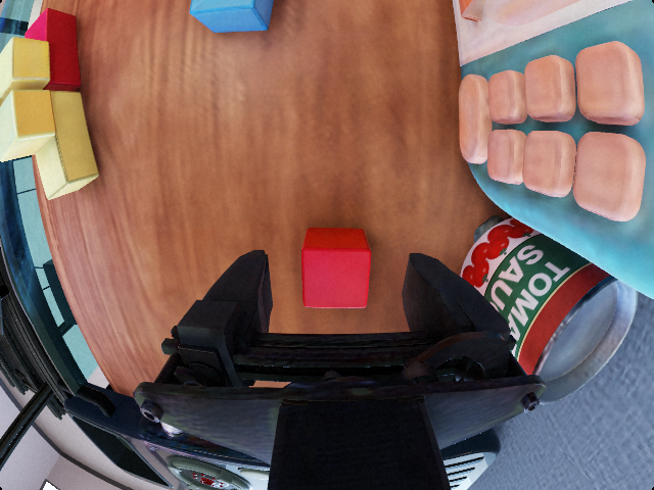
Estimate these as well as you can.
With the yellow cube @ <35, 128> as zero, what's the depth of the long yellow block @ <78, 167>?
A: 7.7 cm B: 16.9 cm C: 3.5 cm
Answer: C
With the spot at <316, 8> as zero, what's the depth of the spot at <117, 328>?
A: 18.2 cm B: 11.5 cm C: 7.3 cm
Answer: C
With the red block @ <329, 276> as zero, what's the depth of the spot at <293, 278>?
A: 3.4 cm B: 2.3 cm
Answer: A
